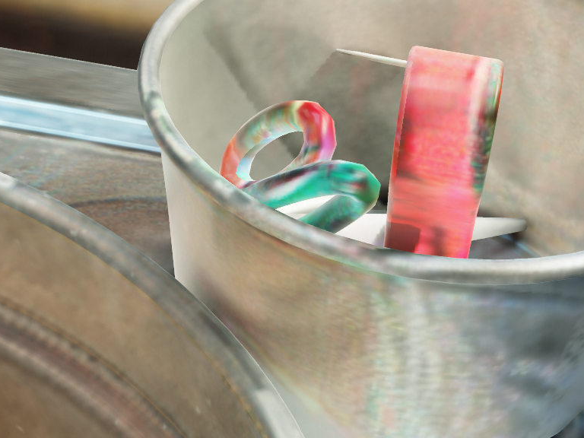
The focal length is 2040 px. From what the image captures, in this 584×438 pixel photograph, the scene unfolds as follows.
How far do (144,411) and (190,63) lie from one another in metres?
0.112

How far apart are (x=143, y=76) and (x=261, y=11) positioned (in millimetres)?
81

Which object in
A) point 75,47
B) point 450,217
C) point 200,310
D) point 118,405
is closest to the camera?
point 450,217

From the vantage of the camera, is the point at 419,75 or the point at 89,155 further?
the point at 89,155

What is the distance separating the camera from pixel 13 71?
0.759 m

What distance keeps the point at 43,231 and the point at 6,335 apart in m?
0.049

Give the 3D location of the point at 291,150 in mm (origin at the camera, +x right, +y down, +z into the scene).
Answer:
(0, -24, 712)

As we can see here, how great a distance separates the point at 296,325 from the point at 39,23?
240 millimetres

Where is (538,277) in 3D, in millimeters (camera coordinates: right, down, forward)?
(67, 16, 555)

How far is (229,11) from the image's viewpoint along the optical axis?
0.667m

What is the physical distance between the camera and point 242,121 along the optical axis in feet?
2.268

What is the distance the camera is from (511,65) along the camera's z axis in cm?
69.9

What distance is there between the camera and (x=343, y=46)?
70.1cm

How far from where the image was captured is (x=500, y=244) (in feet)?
2.350

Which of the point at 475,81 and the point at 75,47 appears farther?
the point at 75,47

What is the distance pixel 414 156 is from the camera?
1.649ft

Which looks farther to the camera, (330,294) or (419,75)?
(330,294)

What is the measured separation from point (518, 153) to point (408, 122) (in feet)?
0.722

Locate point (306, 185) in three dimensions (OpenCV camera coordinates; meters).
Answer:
(0.004, -0.009, 0.551)

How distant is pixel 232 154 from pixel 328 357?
69 mm

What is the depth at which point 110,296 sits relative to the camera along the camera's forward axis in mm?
626

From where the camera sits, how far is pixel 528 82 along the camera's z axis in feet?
2.291

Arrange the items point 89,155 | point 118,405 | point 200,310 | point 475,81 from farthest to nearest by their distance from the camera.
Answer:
1. point 89,155
2. point 118,405
3. point 200,310
4. point 475,81
